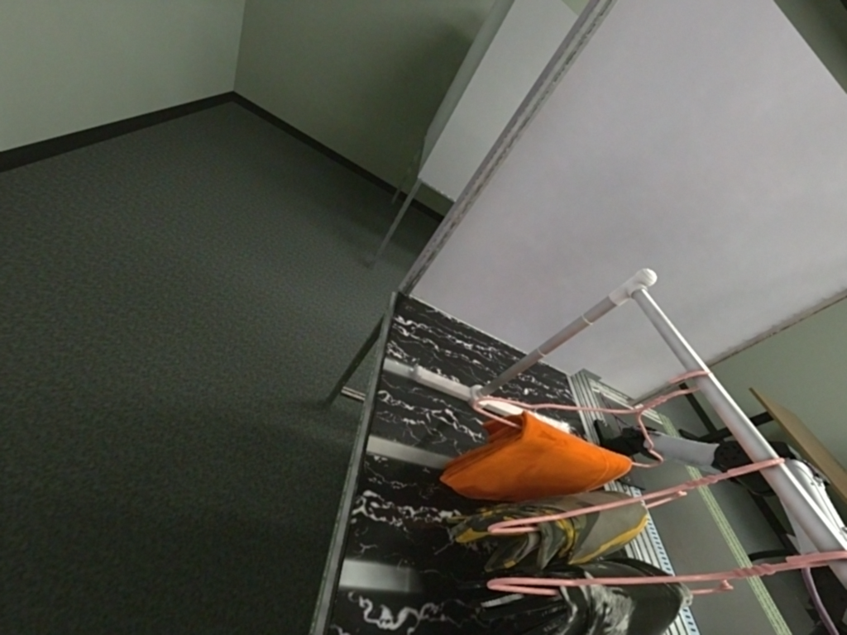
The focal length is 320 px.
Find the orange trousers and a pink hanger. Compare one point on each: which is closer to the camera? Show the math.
Orange trousers: at (531, 455), depth ~ 49.2 cm
Pink hanger: at (686, 391), depth ~ 41.8 cm
Comparison: 41.8 < 49.2
Closer: pink hanger
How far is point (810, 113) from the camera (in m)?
0.634
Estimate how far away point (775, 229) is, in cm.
78.9
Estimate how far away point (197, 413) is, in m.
1.158
